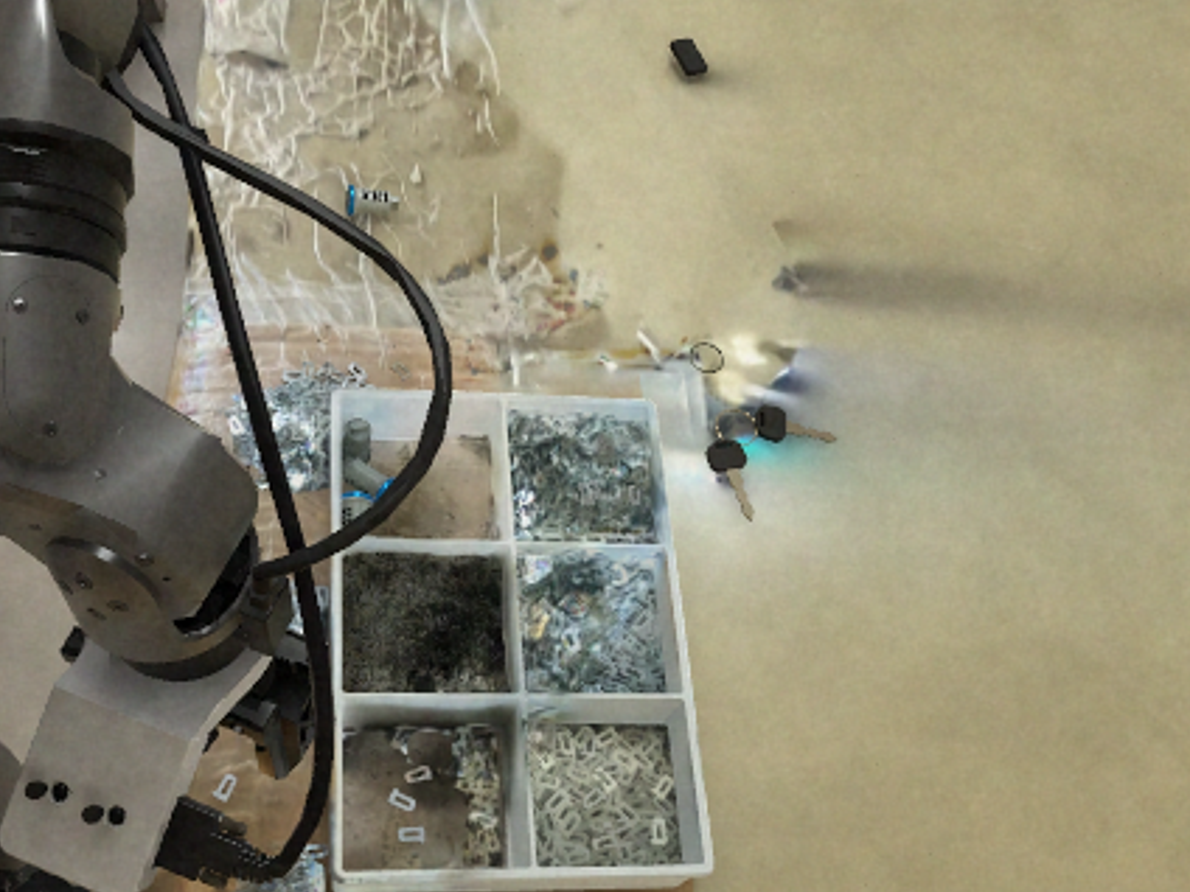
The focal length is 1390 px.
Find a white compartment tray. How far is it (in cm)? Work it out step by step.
Pixel: (472, 517)
Opposite edges: (331, 644), (684, 636)
Size in pixels = sqrt((684 - 331)^2 + (644 - 636)^2) = 353 px
Physical size ≈ 16.2 cm
Depth = focal length * physical size / size in pixels = 1390 * 16.2 / 353 = 63.8 cm
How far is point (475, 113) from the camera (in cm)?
82.9
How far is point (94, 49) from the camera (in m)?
0.419
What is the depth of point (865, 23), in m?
0.928
